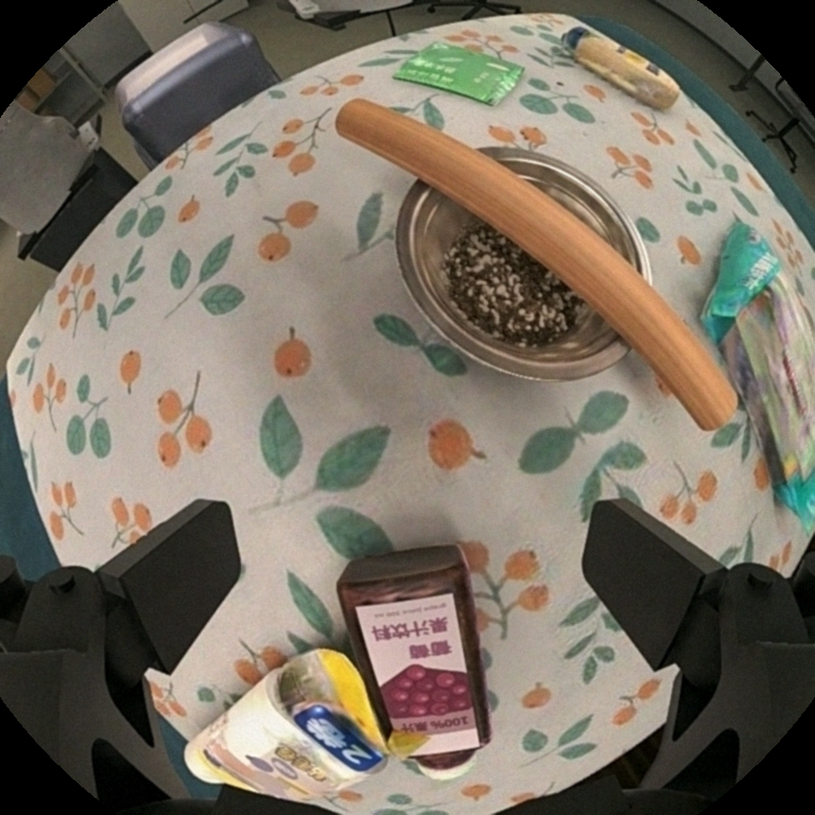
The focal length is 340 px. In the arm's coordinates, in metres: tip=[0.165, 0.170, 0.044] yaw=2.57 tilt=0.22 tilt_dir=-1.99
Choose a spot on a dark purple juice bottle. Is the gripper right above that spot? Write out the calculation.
Dark purple juice bottle: at (392, 602)
Spot straight below the gripper: (416, 482)
Offset right in the picture: about -0.010 m
Offset up in the picture: about -0.049 m
Picture right, in the arm's axes = (cos(yaw), sin(yaw)) = (cos(2.57), sin(2.57)) = (-0.841, 0.541)
Picture up, in the arm's axes = (-sin(yaw), cos(yaw)) = (-0.541, -0.841)
Move = offset right * picture right + offset up * picture up = -0.010 * (-0.841, 0.541) + (-0.049) * (-0.541, -0.841) = (0.035, 0.036) m
New position = tip + move = (0.165, 0.170) + (0.035, 0.036) = (0.200, 0.206) m
Distance to move = sqrt(0.035^2 + 0.036^2) = 0.050 m
Lined up (within 0.02 m)? 0.050 >= 0.02, so no
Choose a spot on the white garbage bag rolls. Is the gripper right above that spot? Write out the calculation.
White garbage bag rolls: at (298, 732)
Spot straight below the gripper: (416, 482)
Offset right in the picture: about -0.063 m
Offset up in the picture: about -0.145 m
Picture right, in the arm's axes = (cos(yaw), sin(yaw)) = (cos(2.57), sin(2.57)) = (-0.841, 0.541)
Picture up, in the arm's axes = (-sin(yaw), cos(yaw)) = (-0.541, -0.841)
Move = offset right * picture right + offset up * picture up = -0.063 * (-0.841, 0.541) + (-0.145) * (-0.541, -0.841) = (0.131, 0.088) m
New position = tip + move = (0.165, 0.170) + (0.131, 0.088) = (0.296, 0.258) m
Distance to move = sqrt(0.131^2 + 0.088^2) = 0.158 m
Lined up (within 0.02 m)? 0.158 >= 0.02, so no
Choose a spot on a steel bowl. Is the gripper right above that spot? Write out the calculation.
Steel bowl: at (423, 261)
Spot straight below the gripper: (416, 482)
Offset right in the picture: about 0.005 m
Offset up in the picture: about 0.105 m
Picture right, in the arm's axes = (cos(yaw), sin(yaw)) = (cos(2.57), sin(2.57)) = (-0.841, 0.541)
Picture up, in the arm's axes = (-sin(yaw), cos(yaw)) = (-0.541, -0.841)
Move = offset right * picture right + offset up * picture up = 0.005 * (-0.841, 0.541) + 0.105 * (-0.541, -0.841) = (-0.061, -0.086) m
New position = tip + move = (0.165, 0.170) + (-0.061, -0.086) = (0.104, 0.084) m
Distance to move = sqrt((-0.061)^2 + (-0.086)^2) = 0.105 m
Lined up (within 0.02 m)? 0.105 >= 0.02, so no
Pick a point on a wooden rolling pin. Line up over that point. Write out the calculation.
Wooden rolling pin: at (388, 126)
Spot straight below the gripper: (416, 482)
Offset right in the picture: about -0.010 m
Offset up in the picture: about 0.166 m
Picture right, in the arm's axes = (cos(yaw), sin(yaw)) = (cos(2.57), sin(2.57)) = (-0.841, 0.541)
Picture up, in the arm's axes = (-sin(yaw), cos(yaw)) = (-0.541, -0.841)
Move = offset right * picture right + offset up * picture up = -0.010 * (-0.841, 0.541) + 0.166 * (-0.541, -0.841) = (-0.081, -0.145) m
New position = tip + move = (0.165, 0.170) + (-0.081, -0.145) = (0.084, 0.025) m
Distance to move = sqrt((-0.081)^2 + (-0.145)^2) = 0.166 m
Already lined up (within 0.02 m)? 0.166 >= 0.02, so no
